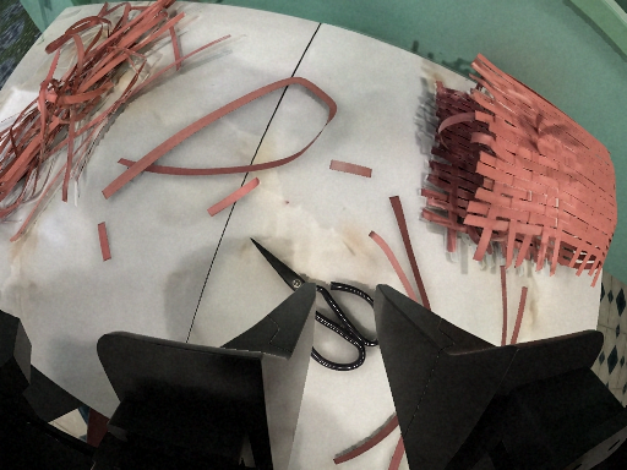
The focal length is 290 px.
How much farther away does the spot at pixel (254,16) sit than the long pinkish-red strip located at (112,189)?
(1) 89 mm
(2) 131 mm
(1)

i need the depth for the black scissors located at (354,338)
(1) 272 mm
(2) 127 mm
(1)

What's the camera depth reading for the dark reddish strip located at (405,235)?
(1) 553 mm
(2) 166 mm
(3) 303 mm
(3)

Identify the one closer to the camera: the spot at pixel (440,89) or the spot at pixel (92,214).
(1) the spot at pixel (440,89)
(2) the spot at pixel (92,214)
(2)

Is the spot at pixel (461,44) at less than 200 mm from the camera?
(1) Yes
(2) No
(2)

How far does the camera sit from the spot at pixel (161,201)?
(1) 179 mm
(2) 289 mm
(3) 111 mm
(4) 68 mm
(2)

